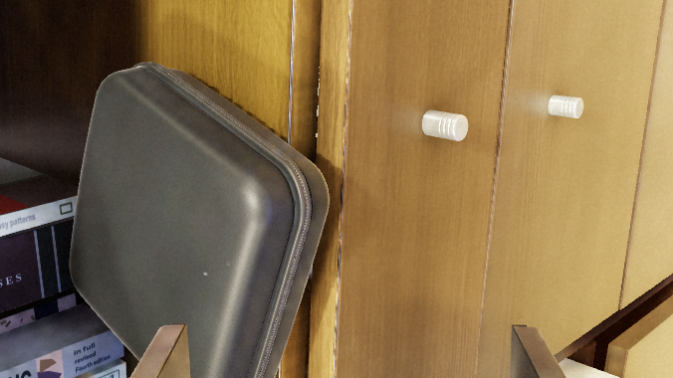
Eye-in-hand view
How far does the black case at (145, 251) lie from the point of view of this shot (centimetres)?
29.6 cm

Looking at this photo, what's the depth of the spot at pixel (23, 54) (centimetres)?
43.4 cm

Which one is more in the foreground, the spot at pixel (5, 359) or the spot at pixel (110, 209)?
the spot at pixel (110, 209)

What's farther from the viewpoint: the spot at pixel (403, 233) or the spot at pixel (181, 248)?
the spot at pixel (403, 233)

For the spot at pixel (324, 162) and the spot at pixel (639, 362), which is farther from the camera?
the spot at pixel (639, 362)

